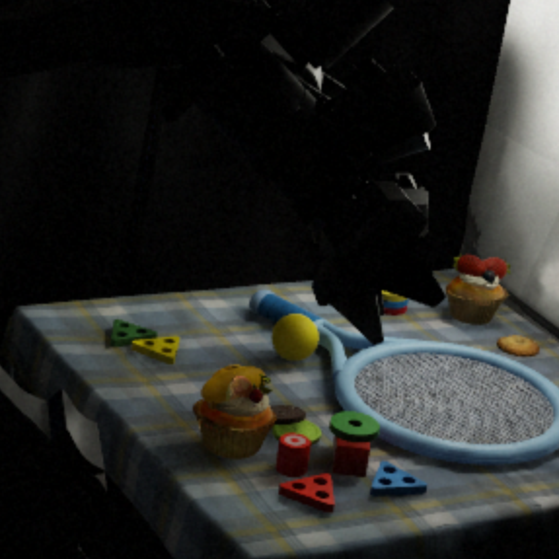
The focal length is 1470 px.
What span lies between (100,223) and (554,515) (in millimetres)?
870

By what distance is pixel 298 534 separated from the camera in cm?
117.8

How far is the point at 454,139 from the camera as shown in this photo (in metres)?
2.20

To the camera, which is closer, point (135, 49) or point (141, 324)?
point (135, 49)

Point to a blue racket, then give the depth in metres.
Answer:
(448,452), 1.309 metres

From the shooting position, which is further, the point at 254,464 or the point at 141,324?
the point at 141,324

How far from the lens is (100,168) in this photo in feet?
6.27

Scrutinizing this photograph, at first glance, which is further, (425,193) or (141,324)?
(141,324)

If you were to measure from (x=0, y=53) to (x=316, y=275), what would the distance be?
50.4 centimetres

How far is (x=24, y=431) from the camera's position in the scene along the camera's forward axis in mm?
954

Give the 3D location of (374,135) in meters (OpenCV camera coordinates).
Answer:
(0.060, -0.090, 0.915)

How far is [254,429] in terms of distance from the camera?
1.26 m

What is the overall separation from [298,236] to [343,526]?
92.4 centimetres

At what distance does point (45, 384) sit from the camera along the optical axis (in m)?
1.45

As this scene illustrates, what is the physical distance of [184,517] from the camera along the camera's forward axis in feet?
4.00

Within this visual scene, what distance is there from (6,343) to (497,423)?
1.708 ft

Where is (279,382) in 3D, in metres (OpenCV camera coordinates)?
(0.000, 0.100, 1.430)

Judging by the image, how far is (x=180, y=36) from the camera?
0.85m

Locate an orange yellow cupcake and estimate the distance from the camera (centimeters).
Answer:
(228,417), 126.2 centimeters
